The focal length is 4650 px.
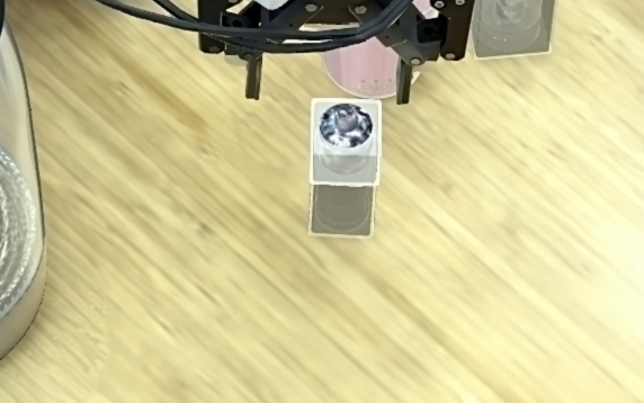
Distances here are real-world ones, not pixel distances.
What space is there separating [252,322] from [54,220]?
0.125m

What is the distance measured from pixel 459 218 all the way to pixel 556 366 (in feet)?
0.348

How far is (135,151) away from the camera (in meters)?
2.540

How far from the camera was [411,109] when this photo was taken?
256.1 cm

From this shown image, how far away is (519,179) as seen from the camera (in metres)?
2.538

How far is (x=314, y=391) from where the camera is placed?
8.063 feet

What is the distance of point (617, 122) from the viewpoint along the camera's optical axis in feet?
8.403

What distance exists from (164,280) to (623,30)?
306 millimetres

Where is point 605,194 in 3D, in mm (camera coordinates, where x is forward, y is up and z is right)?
(2534, 4, 154)

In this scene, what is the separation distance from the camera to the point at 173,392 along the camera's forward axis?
2455 millimetres

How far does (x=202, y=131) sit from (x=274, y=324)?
131 mm

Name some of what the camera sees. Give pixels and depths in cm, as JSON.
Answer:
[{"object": "small clear block", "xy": [342, 206], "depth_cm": 248.8}]

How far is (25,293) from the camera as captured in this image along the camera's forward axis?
2441mm

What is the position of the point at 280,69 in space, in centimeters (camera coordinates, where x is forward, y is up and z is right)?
(257.4, 7.3, -2.3)

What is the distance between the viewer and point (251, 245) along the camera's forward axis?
2508mm
